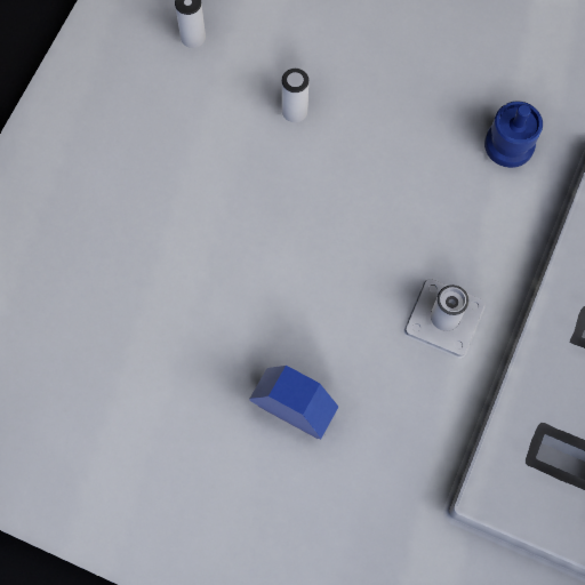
the spot at (414,7) range from camera (centimeters) ... 34.3
the spot at (570,330) distance from lens (centimeters) ... 30.2
straight-line distance the small blue block near (299,400) to the spot at (256,142) (centimeters) ... 8.8
the spot at (218,233)–the spot at (570,330) distance (centimeters) ... 10.1
deeper object, the small blue block near (299,400) vs the spot at (481,46) ... spot at (481,46)
